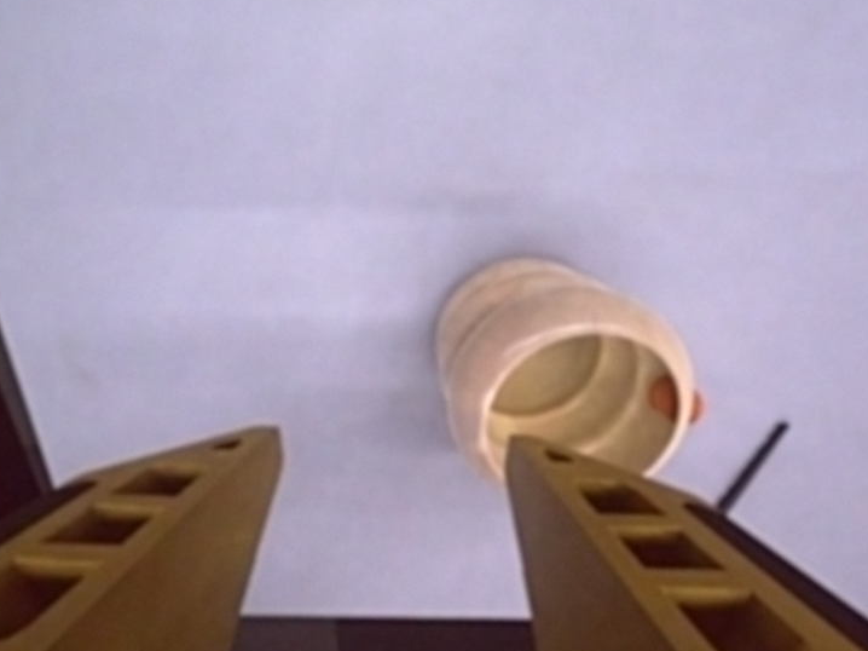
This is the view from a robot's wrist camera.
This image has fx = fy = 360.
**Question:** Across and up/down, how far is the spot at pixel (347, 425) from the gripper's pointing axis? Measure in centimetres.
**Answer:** The gripper should go 4 centimetres left and 12 centimetres down.

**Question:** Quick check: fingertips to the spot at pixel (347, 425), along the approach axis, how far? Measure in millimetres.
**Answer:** Around 128 millimetres forward.

